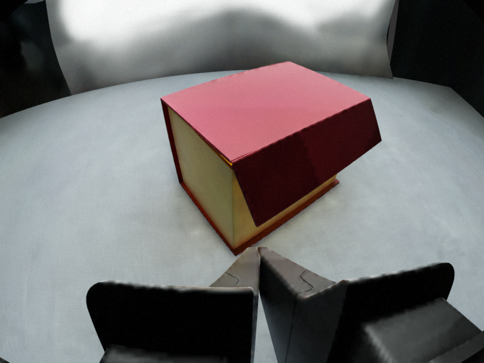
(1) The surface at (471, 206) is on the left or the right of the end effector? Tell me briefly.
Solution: Right, judging by the image.
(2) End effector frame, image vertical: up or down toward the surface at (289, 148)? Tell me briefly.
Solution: Up.
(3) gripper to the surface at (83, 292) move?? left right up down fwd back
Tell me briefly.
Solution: Travel 140 mm left, 69 mm down and 52 mm forward.
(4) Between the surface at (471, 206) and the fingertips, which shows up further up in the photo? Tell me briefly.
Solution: The surface at (471, 206) is further up in the photo.
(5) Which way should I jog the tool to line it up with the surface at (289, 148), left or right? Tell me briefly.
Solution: Pretty sure it's right.
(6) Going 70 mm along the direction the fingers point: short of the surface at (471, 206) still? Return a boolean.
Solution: True
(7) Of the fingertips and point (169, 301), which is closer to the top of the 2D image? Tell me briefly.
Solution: The fingertips are closer to the top edge than point (169, 301).
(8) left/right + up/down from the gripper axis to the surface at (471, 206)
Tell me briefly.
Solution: The gripper should go 308 mm right and 20 mm down.
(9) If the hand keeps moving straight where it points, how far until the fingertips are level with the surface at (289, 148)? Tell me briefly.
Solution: Estimated 37 mm.
